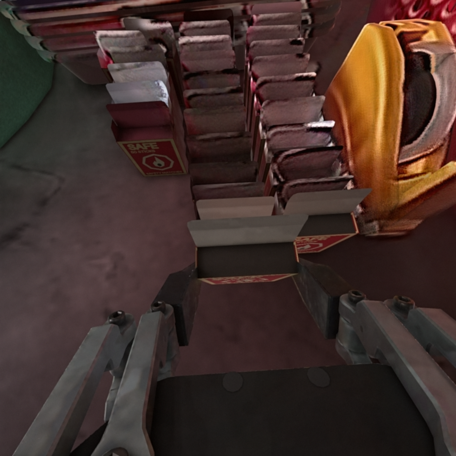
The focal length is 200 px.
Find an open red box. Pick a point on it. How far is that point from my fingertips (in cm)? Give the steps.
Where the fingertips would meet: pixel (244, 259), depth ≈ 13.8 cm
Open red box: pixel (254, 259), depth ≈ 11.4 cm
Ahead = object depth - fingertip depth = 11.4 - 13.8 = -2.4 cm
Right of the fingertips ≈ 0.4 cm
Down from the fingertips ≈ -0.4 cm
Distance = sqrt(ahead^2 + right^2 + down^2) = sqrt((-2.4)^2 + 0.4^2 + (-0.4)^2) = 2.5 cm
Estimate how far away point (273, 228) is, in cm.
10.0
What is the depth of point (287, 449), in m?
0.03
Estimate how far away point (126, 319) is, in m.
0.07
